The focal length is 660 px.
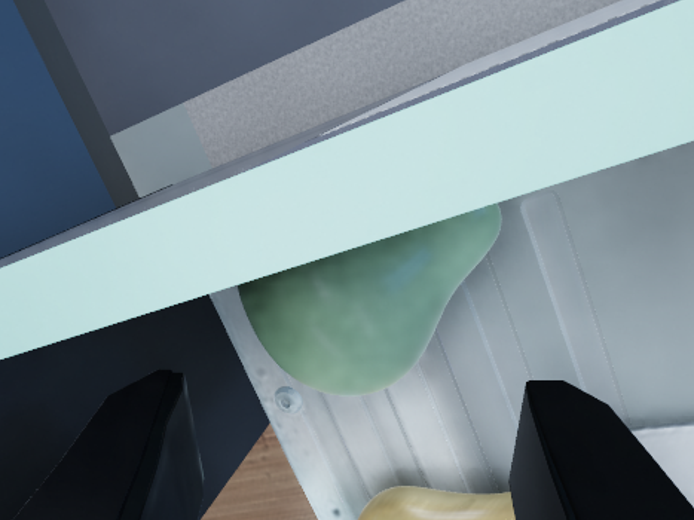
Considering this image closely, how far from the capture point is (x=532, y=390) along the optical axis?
0.095m

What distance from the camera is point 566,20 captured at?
0.605m

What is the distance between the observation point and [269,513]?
0.702 feet

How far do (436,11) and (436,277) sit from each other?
1.875ft

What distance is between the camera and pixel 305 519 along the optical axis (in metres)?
0.210

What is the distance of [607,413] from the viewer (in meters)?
0.091

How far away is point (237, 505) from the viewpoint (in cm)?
21.7

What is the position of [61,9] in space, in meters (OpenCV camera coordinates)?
(-0.315, -0.276, 0.752)

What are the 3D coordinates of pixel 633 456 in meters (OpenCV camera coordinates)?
(0.037, 0.025, 0.083)

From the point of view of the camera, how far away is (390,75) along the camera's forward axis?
2.191 ft

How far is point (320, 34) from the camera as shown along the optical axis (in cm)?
67.6

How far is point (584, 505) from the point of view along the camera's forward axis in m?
0.075

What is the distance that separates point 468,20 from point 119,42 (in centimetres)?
38.2

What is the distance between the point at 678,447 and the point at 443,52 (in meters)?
0.560

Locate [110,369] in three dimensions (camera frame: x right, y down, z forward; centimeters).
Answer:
(-4.7, 2.2, 13.1)

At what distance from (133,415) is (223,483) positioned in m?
0.069

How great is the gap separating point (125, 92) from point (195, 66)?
3.79 inches
